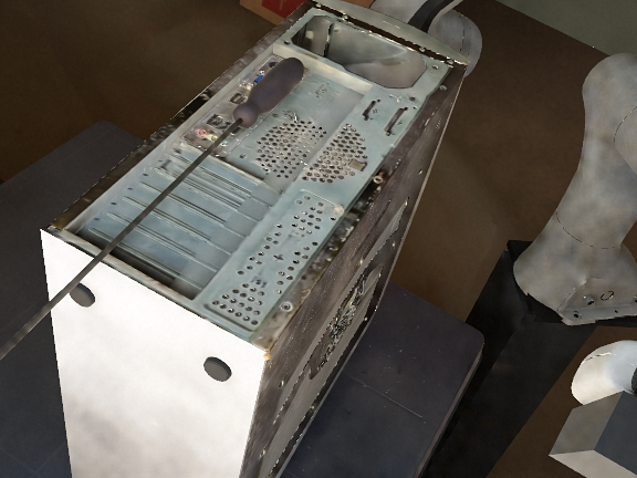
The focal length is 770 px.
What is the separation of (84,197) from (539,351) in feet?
3.13

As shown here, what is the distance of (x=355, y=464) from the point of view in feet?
3.24

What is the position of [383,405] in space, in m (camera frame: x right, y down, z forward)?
(0.089, 0.229, 1.059)

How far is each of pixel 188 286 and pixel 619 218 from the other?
0.78 meters

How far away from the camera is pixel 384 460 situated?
1000mm

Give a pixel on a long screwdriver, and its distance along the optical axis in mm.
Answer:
(294, 72), 714 mm

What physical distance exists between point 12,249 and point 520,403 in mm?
930

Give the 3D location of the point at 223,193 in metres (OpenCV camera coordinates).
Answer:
(-0.077, -0.037, 0.627)

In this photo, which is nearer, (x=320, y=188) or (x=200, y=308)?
(x=200, y=308)

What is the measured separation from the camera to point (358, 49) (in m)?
0.83

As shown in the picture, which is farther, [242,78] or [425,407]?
[425,407]

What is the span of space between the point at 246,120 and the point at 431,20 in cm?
37.9

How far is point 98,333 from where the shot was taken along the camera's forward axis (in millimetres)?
605

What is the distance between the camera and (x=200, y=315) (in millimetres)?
523

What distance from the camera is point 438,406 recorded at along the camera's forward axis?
1.08 metres

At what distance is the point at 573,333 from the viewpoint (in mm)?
1290

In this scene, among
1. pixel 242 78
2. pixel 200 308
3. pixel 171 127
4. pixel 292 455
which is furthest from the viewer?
pixel 292 455

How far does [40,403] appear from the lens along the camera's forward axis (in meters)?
0.96
